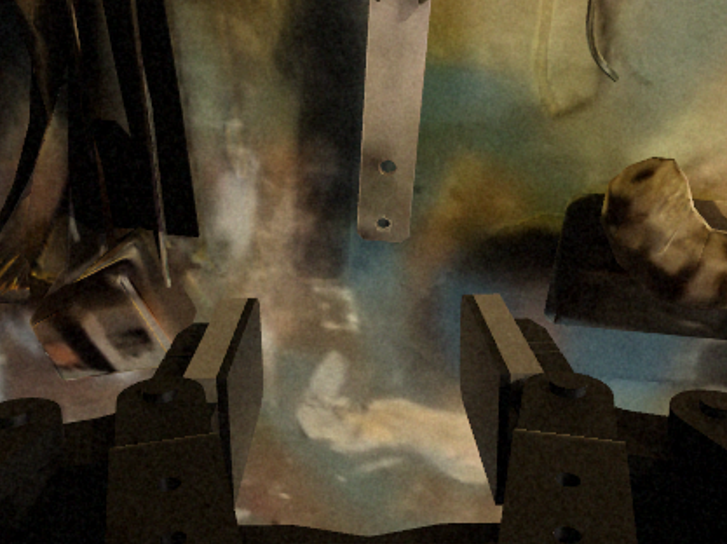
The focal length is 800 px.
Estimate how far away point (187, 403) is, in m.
0.108
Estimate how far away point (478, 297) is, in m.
0.148
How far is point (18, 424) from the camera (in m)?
0.103
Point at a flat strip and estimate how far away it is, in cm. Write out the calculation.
Position in the image: (382, 135)
Endpoints: (364, 97), (421, 101)
Span in pixels = sqrt((421 - 364)^2 + (101 - 97)^2) = 57 px
Actual span: about 2.1 cm
Distance = focal length * actual span / span in pixels = 800 * 2.1 / 57 = 29.5 cm
